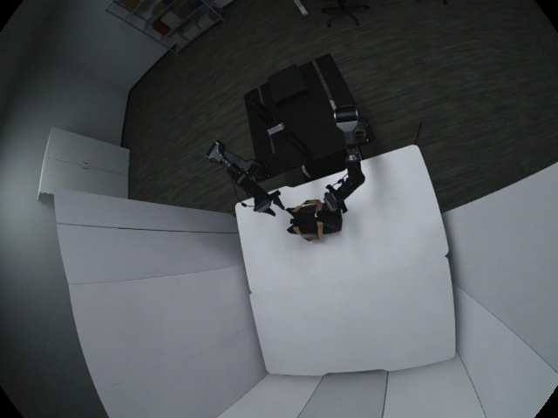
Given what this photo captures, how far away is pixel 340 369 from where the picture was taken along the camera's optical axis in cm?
106.7

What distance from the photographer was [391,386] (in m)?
0.820

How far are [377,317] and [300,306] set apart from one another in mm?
442

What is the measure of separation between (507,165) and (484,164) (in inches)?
10.44

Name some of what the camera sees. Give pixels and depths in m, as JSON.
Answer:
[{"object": "black bag", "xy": [308, 222], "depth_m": 1.077}]

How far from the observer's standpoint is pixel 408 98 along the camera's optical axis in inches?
67.01

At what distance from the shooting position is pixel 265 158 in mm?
1422

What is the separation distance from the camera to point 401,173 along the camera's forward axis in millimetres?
1054

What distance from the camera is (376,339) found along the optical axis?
101.0 centimetres

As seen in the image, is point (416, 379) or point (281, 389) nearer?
point (416, 379)

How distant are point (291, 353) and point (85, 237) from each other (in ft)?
4.302

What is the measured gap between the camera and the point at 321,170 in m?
1.676

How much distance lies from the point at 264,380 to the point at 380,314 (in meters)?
0.882

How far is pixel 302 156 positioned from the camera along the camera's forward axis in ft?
4.278

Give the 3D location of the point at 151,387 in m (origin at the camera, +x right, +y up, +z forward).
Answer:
(-0.530, -0.740, 0.632)

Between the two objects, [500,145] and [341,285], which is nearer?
[341,285]

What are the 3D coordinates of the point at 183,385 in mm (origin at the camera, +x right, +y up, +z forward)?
(-442, -817, 765)

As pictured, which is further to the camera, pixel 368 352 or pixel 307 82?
pixel 307 82
